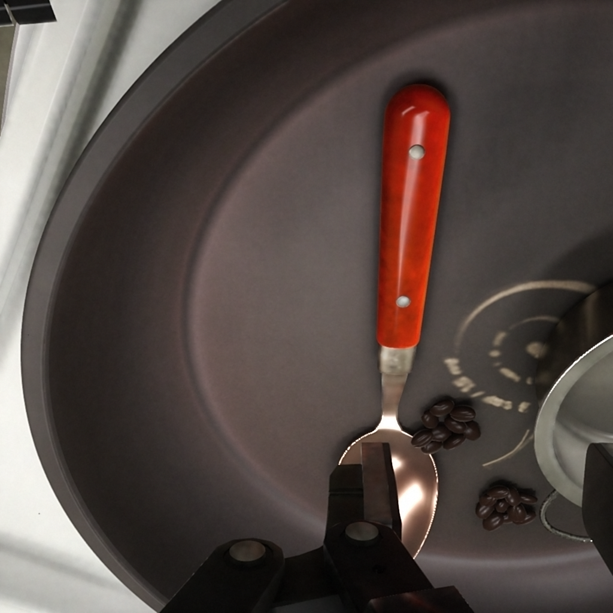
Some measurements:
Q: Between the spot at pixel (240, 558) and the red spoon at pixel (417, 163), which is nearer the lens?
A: It's the spot at pixel (240, 558).
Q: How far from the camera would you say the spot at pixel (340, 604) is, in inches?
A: Roughly 4.3 inches.
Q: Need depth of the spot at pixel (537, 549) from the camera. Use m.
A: It's 0.311 meters away.
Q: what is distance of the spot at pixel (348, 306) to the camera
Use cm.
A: It's 24.1 centimeters away.
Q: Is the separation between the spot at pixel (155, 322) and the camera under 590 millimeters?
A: yes
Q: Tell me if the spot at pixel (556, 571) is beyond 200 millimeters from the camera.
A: yes
